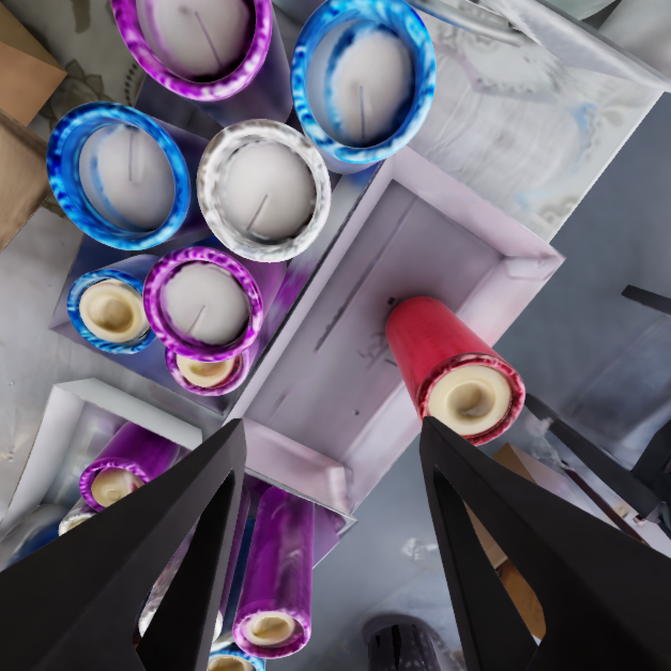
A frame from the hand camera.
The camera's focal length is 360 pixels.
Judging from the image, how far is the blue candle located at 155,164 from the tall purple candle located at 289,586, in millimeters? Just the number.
262
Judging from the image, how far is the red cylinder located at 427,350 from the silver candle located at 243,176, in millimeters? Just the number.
120
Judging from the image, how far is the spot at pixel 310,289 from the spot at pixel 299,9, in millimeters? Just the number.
153
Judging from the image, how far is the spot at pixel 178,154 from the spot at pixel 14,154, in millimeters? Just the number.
71
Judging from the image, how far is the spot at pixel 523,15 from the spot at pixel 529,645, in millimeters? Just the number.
171
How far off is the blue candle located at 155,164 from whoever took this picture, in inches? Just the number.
5.6
